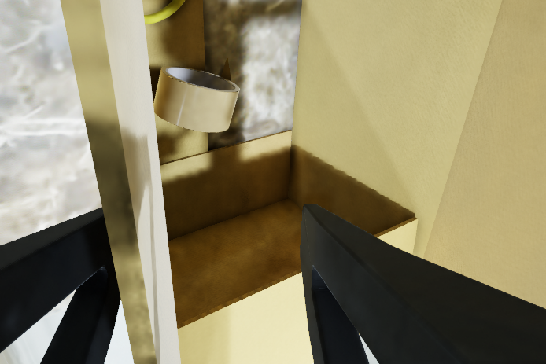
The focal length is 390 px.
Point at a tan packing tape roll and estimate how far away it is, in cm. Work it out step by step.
Pixel: (178, 90)
Endpoints: (158, 82), (236, 99)
Size in the image = √((236 - 158)² + (99 - 82)²) = 80 px
Real size ≈ 8.7 cm
Distance = focal length · real size / size in the image = 390 · 8.7 / 80 = 42.4 cm
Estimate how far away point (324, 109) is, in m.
0.530
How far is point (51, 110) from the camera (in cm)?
42.8
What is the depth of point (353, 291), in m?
0.051
